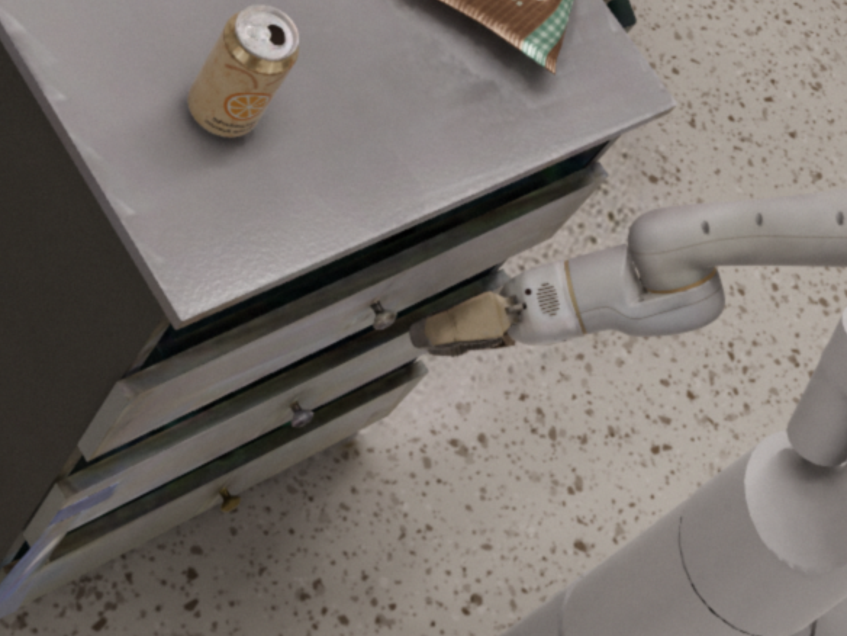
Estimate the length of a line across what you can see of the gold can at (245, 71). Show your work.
Real size ≈ 6.6 cm
Edge pixels: (210, 50), (278, 91)
Size in the image = sqrt((278 - 210)^2 + (91 - 50)^2) = 79 px
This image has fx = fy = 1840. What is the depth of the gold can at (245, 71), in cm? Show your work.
Depth = focal length * real size / size in the image = 1840 * 6.6 / 79 = 153.7 cm
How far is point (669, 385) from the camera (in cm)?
273.2
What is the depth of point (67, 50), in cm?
157.1
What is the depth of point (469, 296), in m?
2.082
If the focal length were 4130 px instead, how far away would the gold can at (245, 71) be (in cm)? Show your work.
Depth = focal length * real size / size in the image = 4130 * 6.6 / 79 = 345.0 cm
